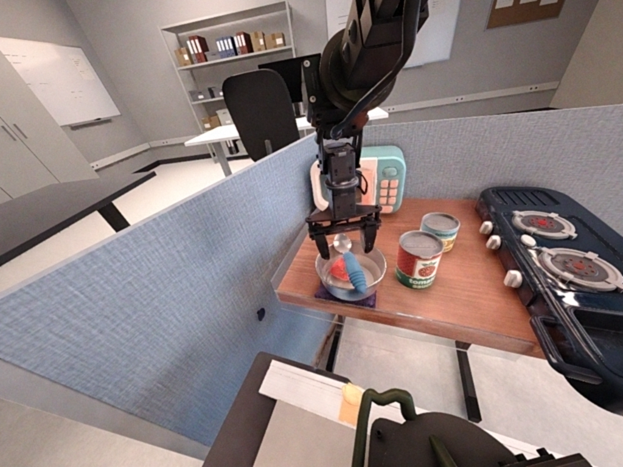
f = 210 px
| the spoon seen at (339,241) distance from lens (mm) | 396 |
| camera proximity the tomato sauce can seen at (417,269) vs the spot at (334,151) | spot at (334,151) |
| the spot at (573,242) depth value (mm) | 345 |
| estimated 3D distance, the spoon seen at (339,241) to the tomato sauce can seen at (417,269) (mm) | 139 |
